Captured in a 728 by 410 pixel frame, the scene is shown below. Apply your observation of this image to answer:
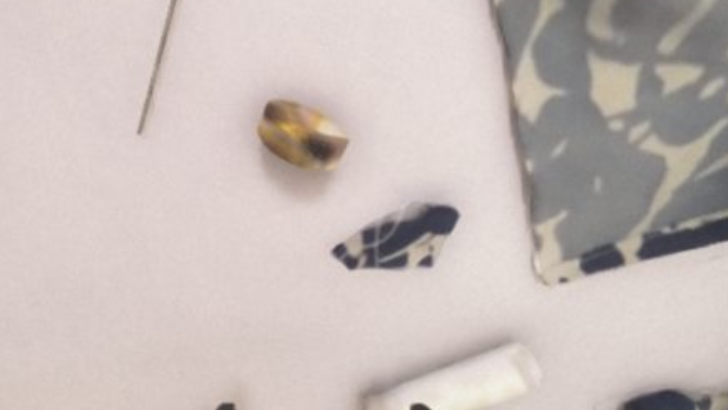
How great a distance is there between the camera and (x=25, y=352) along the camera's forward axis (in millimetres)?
127

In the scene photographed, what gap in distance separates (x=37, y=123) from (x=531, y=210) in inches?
4.66

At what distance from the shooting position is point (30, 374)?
0.131 metres

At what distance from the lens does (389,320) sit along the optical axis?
0.154 m

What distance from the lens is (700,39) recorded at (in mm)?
118

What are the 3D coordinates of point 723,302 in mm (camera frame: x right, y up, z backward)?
(115, -36, -187)

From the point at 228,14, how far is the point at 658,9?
79 mm

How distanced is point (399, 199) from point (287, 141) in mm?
43

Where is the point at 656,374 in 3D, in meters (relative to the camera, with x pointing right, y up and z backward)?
(0.106, -0.067, -0.204)

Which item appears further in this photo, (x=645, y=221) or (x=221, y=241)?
(x=645, y=221)

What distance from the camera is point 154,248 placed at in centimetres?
12.0

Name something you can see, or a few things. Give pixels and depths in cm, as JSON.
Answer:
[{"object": "small round trinket", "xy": [317, 146], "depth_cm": 9.7}, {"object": "small cream cylinder", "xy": [392, 404], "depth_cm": 16.2}, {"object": "small blue fabric scrap", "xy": [392, 250], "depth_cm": 13.7}]

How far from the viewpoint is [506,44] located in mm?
115

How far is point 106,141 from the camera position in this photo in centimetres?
10.4

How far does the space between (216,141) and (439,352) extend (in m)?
0.102

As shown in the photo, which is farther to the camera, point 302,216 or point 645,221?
point 645,221

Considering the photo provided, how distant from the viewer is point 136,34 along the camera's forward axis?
95mm
